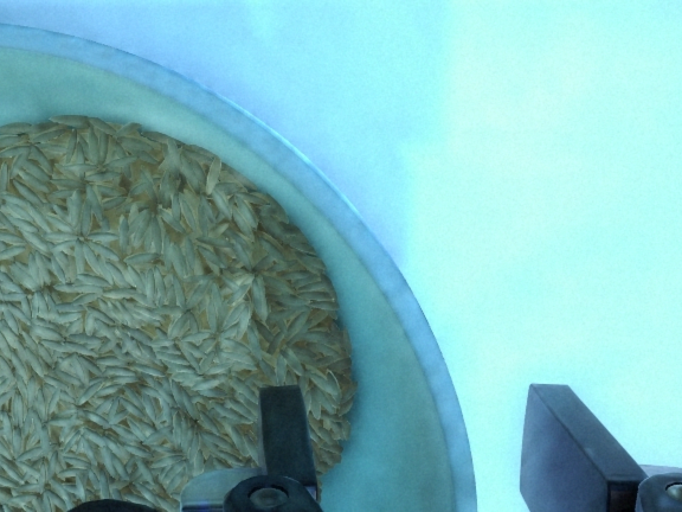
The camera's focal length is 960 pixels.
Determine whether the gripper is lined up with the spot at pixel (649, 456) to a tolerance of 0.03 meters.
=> No
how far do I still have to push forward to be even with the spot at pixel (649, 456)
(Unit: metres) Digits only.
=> 0.032
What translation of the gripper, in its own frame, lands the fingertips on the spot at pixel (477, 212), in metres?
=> right: 0.021, up: 0.031, forward: 0.041
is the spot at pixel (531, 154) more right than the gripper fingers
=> Yes
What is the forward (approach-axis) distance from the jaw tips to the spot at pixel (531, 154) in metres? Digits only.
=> 0.039
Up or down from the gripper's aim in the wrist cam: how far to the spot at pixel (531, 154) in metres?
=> up: 0.043
